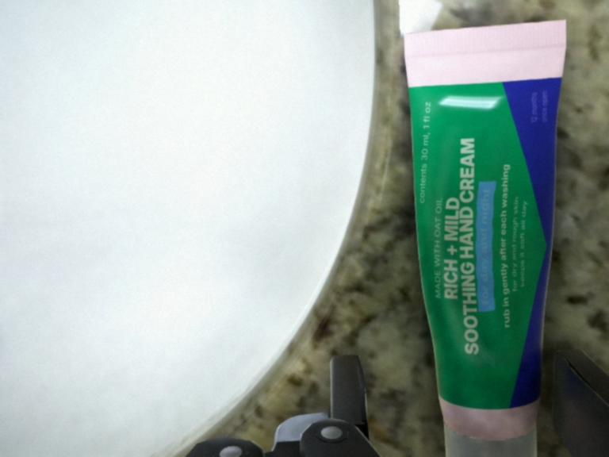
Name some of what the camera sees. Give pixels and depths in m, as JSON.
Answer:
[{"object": "green tube", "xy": [476, 93], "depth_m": 0.149}]

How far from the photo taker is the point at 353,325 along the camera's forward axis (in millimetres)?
174

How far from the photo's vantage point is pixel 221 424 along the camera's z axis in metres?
0.186

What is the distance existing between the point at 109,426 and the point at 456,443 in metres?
0.145

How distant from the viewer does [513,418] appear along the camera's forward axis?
0.500 feet

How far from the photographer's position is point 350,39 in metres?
0.232

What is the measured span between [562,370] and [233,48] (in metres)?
0.197

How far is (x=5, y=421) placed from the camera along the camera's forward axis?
0.260 m

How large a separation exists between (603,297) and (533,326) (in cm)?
2.9

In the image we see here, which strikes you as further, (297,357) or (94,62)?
(94,62)

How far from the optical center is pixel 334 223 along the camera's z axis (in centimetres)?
22.5

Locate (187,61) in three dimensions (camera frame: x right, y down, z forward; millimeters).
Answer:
(-54, -77, 291)

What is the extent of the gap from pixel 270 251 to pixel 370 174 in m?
0.093

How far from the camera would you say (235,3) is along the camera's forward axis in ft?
0.922

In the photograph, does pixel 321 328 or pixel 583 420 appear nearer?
pixel 583 420

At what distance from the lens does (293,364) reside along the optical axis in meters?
0.178

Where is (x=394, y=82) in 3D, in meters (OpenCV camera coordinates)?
(0.023, -0.037, 0.160)

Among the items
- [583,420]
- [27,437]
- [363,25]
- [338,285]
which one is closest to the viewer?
[583,420]
